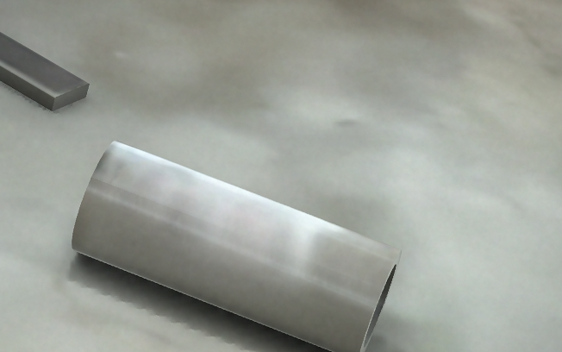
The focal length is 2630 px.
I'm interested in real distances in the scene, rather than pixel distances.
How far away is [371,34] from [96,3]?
0.10 m

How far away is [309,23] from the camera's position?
0.88 metres

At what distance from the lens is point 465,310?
740 mm

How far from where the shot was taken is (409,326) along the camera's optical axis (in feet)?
2.38

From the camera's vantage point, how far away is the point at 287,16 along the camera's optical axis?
87.5 centimetres

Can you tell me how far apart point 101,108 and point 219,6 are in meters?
0.10

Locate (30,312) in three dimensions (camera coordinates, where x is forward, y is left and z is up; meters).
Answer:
(0.679, 0.065, -0.035)

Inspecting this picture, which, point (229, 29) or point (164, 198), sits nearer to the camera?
point (164, 198)

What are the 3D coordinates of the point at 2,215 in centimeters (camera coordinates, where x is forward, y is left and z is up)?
(71.7, 7.6, -1.1)

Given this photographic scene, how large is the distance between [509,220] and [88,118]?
0.428ft

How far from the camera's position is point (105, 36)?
2.713 ft

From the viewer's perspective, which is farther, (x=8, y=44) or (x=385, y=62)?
(x=385, y=62)

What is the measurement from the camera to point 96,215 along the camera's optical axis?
692 millimetres

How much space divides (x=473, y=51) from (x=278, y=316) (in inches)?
8.90

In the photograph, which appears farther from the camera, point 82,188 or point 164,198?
point 82,188

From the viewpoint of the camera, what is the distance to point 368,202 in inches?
30.68

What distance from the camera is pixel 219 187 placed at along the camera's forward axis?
69.6cm
